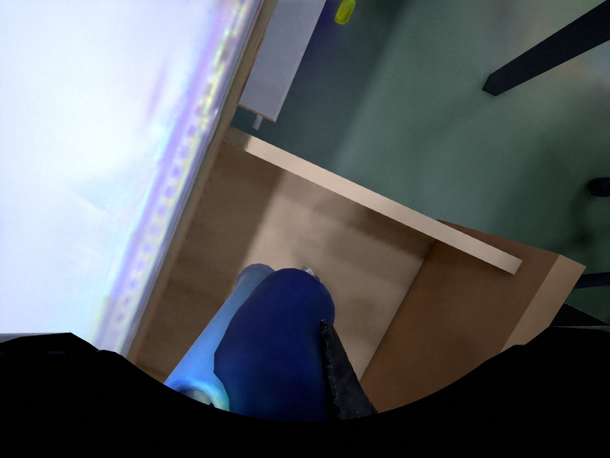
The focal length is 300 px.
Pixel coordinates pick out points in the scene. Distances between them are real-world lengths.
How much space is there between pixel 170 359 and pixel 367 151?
0.710m

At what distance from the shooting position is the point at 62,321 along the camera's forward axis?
0.492 ft

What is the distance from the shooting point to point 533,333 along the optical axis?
16.8 cm

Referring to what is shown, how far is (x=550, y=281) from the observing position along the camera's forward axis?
16.3 centimetres

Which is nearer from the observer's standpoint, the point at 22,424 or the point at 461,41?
the point at 22,424

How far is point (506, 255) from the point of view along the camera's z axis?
0.604 feet

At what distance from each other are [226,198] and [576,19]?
2.284 feet

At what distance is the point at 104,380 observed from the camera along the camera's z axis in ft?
0.047

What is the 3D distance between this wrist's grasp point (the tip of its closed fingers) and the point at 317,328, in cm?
1.6

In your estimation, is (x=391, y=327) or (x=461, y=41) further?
(x=461, y=41)

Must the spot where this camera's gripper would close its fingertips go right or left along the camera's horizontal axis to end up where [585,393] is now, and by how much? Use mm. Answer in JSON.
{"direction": "right", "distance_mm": 23}

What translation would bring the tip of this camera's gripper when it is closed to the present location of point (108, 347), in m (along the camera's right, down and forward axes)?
(-0.088, 0.020, 0.036)

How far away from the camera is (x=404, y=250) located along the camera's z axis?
0.313 metres

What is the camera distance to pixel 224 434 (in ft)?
0.049

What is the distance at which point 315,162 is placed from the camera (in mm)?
861

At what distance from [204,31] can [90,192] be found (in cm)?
8.9

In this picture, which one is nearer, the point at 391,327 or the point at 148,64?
the point at 148,64

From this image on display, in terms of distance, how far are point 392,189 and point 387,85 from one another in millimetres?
285

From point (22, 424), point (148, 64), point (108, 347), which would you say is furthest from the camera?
point (108, 347)

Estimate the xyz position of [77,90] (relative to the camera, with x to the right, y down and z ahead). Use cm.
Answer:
(-10.1, -6.2, 13.3)

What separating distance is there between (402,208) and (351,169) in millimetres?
699

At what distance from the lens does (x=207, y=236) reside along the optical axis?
0.321m

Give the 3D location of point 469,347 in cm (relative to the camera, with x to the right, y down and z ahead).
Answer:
(10.7, 7.8, 19.6)

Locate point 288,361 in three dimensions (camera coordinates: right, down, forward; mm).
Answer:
(-4, 34, 77)

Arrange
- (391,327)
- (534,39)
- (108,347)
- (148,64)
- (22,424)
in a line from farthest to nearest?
(534,39) > (391,327) > (108,347) > (148,64) > (22,424)

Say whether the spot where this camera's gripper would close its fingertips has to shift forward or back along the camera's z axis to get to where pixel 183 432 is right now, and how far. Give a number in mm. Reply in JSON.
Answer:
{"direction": "back", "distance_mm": 100}

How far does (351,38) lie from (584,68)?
62.3 cm
